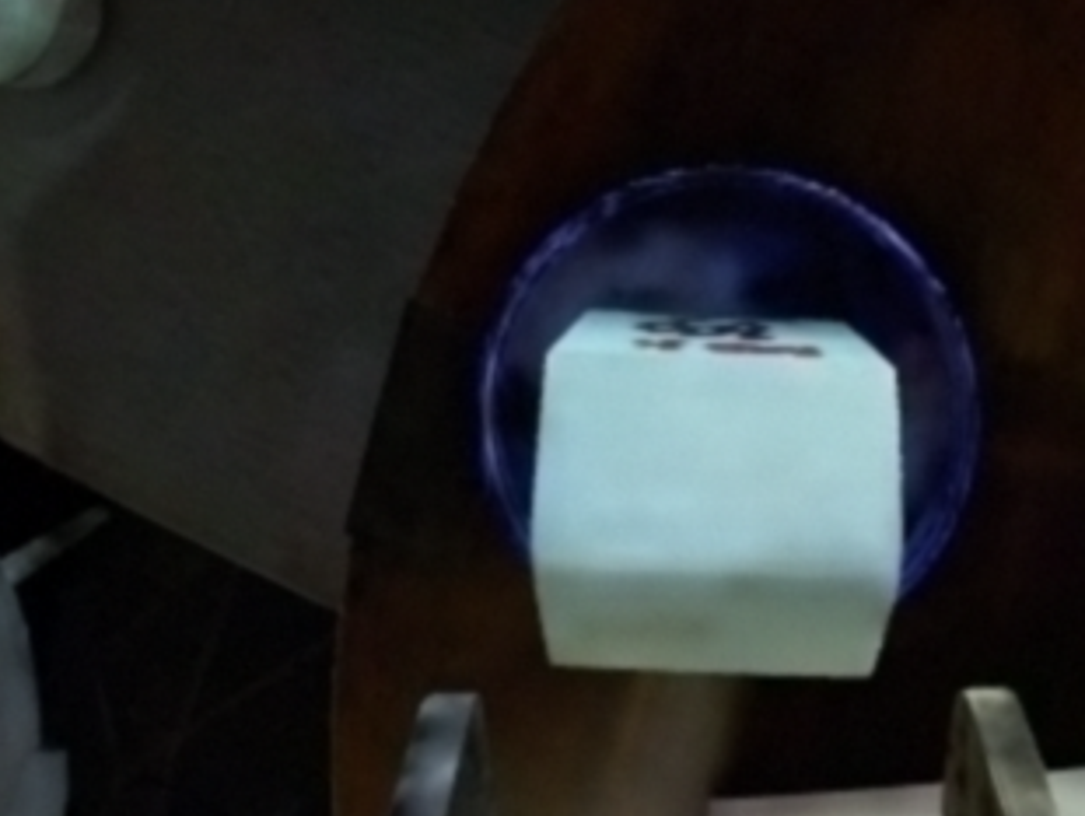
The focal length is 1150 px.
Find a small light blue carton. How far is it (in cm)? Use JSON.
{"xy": [705, 467], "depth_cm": 16.0}
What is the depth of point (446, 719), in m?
0.12
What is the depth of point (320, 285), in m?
0.94
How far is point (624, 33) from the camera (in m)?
0.21
